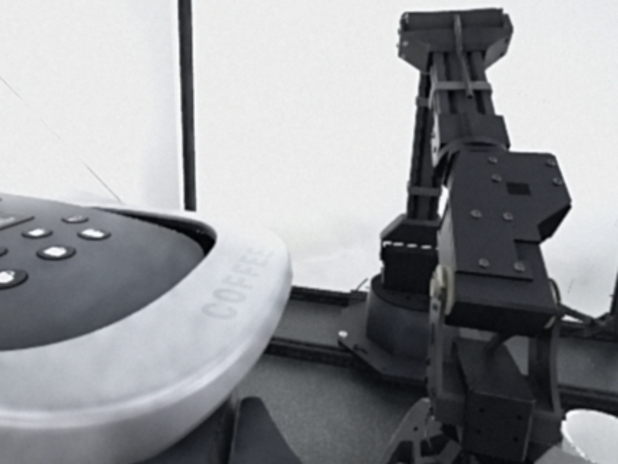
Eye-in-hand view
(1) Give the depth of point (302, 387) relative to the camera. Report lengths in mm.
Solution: 527
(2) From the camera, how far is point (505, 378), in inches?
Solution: 8.4
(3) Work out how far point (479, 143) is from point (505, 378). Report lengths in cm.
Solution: 13.9
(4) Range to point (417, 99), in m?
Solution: 0.468
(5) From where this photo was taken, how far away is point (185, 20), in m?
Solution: 0.596
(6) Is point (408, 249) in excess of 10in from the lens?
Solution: yes
